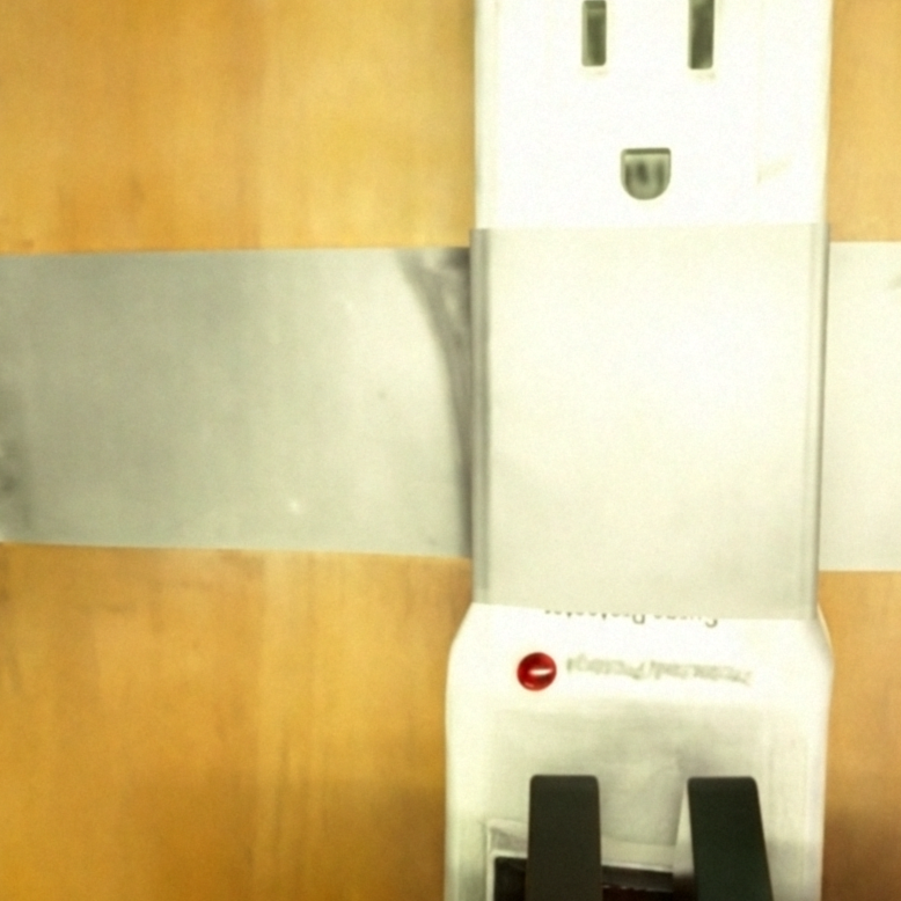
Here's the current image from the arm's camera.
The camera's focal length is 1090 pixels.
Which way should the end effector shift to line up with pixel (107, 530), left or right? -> Confirmed: left.
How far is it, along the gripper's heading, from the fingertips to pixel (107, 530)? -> Estimated 6.3 centimeters.
